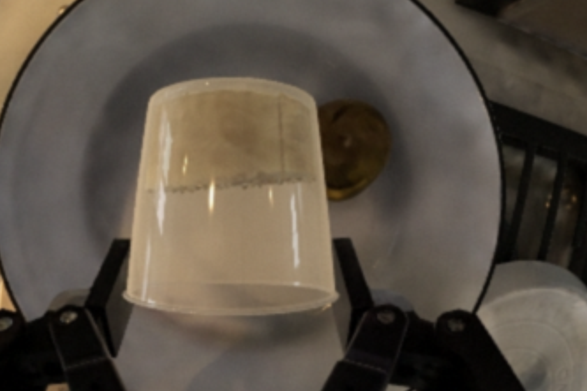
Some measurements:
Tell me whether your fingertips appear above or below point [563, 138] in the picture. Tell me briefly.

The fingertips appear below point [563, 138] in the picture.

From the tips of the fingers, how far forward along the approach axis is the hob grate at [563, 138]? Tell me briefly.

13.9 centimeters ahead.

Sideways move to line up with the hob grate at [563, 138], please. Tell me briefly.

Around 25.3 centimeters to the right.

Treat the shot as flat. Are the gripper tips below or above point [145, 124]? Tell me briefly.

In the shot, the gripper tips are below point [145, 124].

